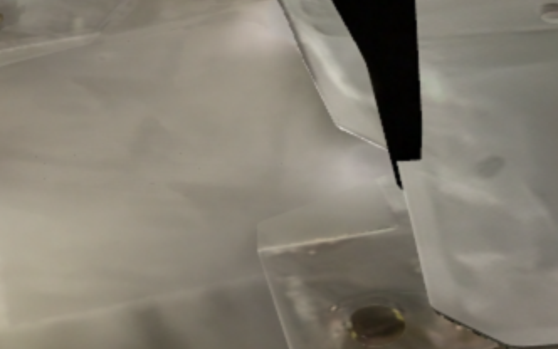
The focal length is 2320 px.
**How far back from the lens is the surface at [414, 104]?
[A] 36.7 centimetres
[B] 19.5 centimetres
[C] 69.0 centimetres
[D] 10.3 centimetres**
[A]

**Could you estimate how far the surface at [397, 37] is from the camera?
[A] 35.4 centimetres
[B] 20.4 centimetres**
[A]

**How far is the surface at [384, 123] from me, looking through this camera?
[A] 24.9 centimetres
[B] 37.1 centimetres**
[B]

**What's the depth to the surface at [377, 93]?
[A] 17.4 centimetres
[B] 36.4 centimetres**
[B]

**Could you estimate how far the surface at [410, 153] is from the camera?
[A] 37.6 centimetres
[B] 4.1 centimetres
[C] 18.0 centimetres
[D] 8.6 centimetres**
[A]

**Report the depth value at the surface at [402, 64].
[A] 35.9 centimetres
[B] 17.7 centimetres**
[A]

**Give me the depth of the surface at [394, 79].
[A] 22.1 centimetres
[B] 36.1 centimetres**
[B]

